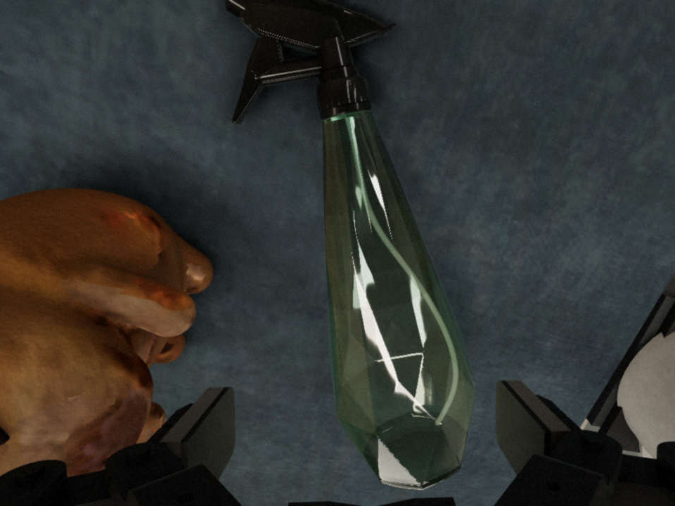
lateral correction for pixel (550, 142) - Right.
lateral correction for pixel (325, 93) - Left.
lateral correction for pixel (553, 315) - Right.
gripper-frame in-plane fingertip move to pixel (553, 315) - Right: 15.3 cm; down: 1.4 cm.
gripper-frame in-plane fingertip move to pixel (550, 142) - Right: 12.7 cm; up: 11.5 cm.
